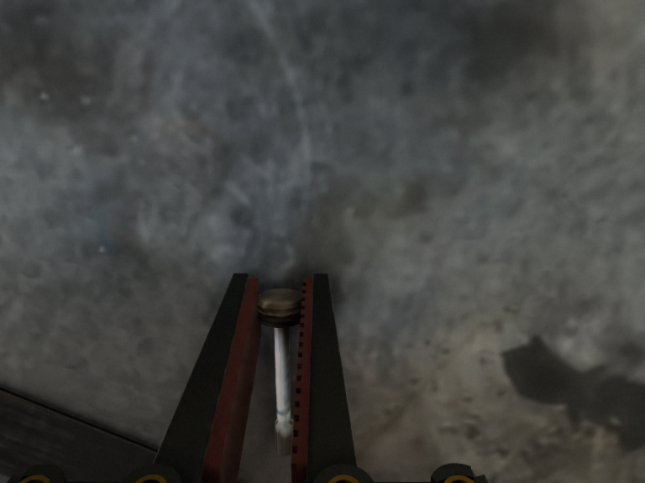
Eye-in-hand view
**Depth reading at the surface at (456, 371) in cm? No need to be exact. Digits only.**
18

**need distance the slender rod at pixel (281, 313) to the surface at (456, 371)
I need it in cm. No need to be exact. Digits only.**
7

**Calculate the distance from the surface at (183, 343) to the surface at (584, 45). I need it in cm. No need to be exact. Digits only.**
16

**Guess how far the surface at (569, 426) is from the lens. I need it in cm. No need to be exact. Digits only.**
19

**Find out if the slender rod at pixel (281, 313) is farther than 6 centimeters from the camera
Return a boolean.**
True

